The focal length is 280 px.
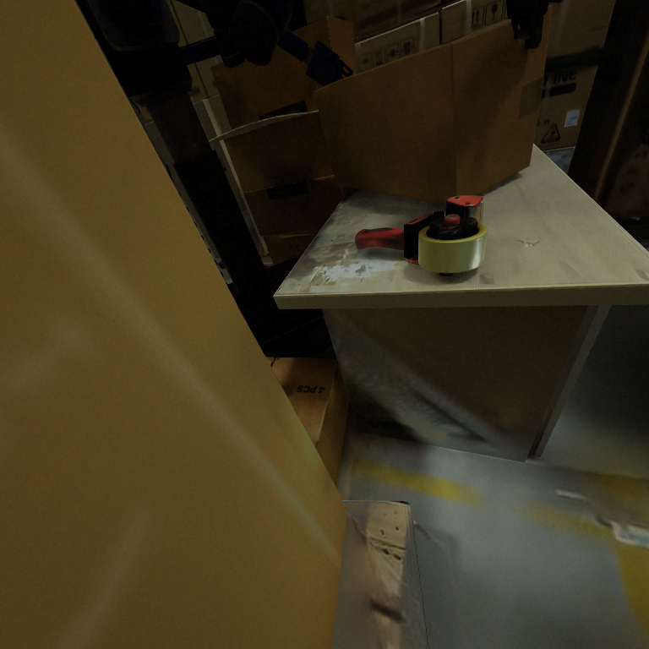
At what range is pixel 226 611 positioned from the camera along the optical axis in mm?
285

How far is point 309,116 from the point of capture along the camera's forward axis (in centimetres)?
120.8

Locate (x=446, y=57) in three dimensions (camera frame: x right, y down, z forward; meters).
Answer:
(0.220, -0.482, 0.513)

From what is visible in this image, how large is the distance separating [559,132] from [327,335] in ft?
4.69

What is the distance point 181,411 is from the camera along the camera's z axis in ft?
0.81

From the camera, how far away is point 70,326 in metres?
0.17

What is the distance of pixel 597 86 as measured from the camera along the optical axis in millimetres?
1415

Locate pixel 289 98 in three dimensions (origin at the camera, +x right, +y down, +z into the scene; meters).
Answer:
(-0.146, -0.942, 1.186)

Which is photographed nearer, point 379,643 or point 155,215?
point 155,215

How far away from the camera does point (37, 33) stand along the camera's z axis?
0.17 m

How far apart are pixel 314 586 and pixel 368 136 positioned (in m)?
1.04

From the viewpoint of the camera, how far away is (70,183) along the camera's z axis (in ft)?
0.58

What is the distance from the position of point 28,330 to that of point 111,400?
6.4 centimetres

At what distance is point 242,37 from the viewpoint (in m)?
0.47

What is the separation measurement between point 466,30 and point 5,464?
1.84 m

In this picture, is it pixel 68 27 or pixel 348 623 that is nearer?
pixel 68 27

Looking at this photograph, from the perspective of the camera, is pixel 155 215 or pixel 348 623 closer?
pixel 155 215
